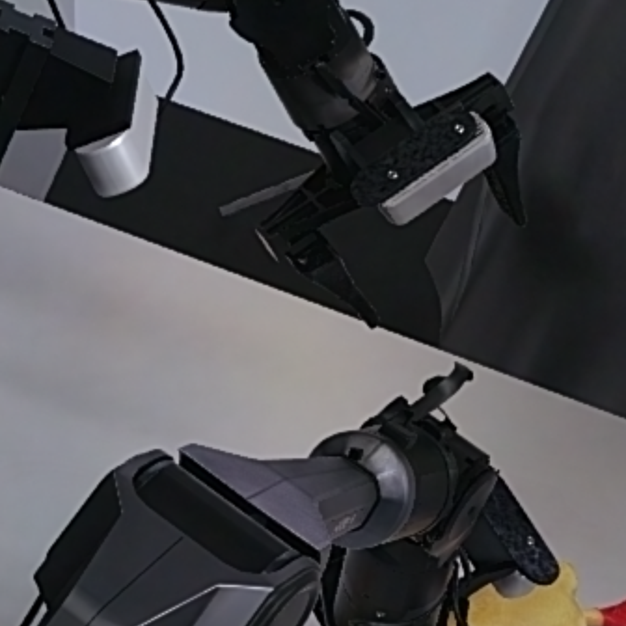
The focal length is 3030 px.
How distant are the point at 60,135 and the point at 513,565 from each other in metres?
0.814

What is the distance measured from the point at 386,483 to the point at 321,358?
815mm

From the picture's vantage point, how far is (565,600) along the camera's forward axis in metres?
1.764

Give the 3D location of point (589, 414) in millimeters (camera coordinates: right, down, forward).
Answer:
(216, 79, 2364)

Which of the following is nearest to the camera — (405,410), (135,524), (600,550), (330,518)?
(135,524)

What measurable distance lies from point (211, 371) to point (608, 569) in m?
0.319

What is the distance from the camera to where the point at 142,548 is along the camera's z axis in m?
1.272

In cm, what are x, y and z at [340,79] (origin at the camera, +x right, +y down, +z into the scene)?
(1.5, -12.9, 167.6)

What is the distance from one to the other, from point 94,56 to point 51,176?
1.032 meters

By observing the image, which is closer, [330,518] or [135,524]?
[135,524]

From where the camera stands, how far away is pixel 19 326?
6.933 ft

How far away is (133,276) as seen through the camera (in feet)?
7.348

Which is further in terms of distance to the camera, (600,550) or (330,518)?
(600,550)

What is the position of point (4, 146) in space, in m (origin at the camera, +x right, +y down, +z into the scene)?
(-0.136, -0.073, 1.337)

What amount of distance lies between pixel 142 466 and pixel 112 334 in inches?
33.62

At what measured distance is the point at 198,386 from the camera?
2.149 meters

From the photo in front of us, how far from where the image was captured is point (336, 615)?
65.06 inches

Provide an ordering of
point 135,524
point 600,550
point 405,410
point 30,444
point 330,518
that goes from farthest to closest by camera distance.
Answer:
point 600,550 → point 30,444 → point 405,410 → point 330,518 → point 135,524

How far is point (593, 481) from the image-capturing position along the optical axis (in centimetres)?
227.7

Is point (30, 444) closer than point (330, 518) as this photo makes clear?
No

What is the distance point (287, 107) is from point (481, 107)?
12.1cm

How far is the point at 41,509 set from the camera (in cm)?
194.0

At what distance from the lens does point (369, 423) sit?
1.519m
